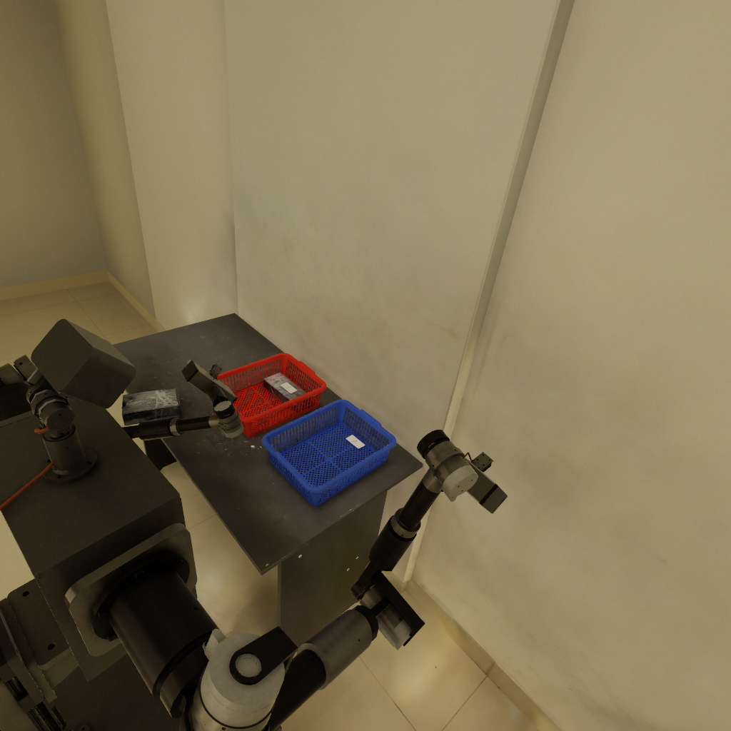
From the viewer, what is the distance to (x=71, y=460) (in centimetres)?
64.0

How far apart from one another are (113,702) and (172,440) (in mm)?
679

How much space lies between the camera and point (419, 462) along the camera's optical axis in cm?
148.4

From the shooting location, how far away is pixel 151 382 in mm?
1666

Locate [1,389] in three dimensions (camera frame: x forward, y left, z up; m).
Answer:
(0.863, 0.689, -0.045)

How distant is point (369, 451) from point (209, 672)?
1027 millimetres

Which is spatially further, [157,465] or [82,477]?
[157,465]

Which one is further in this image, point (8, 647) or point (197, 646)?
point (8, 647)

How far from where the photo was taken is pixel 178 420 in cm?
124.6

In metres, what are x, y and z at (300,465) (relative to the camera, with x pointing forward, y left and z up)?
(1.415, 0.203, -0.309)

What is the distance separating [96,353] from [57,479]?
0.211 meters

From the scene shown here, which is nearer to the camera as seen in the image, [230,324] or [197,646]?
[197,646]

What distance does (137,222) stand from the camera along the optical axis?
9.519ft

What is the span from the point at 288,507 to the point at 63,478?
2.343 ft

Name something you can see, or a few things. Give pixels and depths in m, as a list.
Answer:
- red basket [284,357]: 1.748 m
- blue basket [375,423]: 1.466 m

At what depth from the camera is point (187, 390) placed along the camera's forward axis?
164.9 centimetres

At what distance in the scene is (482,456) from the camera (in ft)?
2.895

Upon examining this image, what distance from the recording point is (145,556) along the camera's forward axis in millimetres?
594
